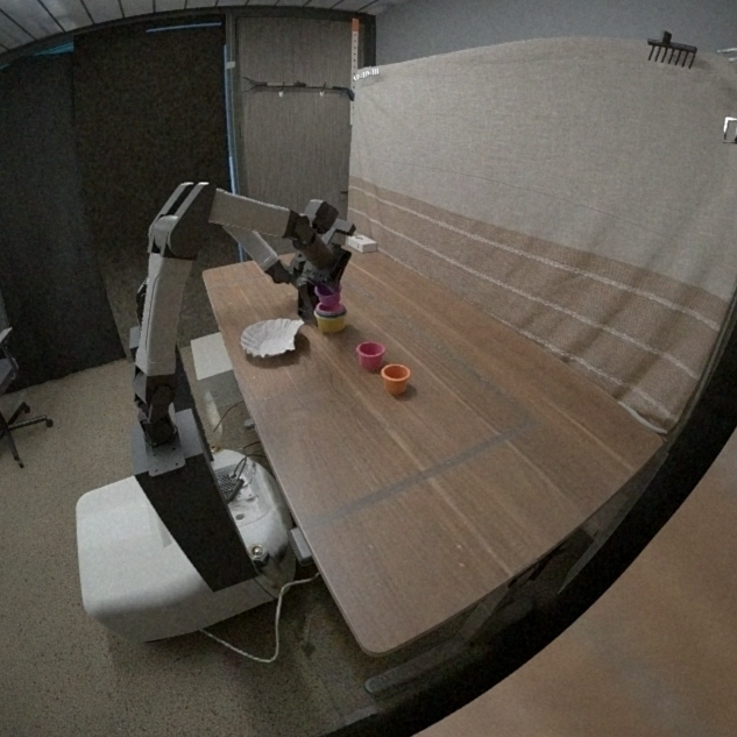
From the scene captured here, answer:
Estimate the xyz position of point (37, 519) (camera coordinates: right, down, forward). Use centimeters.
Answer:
(-163.4, 74.9, 127.8)

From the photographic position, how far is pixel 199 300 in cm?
250.6

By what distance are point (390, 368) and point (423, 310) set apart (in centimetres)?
38.1

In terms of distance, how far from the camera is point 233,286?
126.7 cm

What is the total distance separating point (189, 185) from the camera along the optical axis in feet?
1.744

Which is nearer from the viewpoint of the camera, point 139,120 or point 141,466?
point 141,466

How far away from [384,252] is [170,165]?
1567 mm

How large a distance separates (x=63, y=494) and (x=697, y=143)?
2.616 m

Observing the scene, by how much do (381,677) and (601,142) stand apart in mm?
1569

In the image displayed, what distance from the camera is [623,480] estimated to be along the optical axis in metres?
0.569

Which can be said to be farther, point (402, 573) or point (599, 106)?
point (599, 106)

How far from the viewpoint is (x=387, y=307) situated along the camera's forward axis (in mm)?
1122

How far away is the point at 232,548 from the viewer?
2.646 feet

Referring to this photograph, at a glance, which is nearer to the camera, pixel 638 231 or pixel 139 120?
pixel 638 231

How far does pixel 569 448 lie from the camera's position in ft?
2.110

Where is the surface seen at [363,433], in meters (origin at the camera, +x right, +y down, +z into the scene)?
(-0.008, 0.118, 0.684)

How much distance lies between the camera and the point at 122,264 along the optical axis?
2.079m
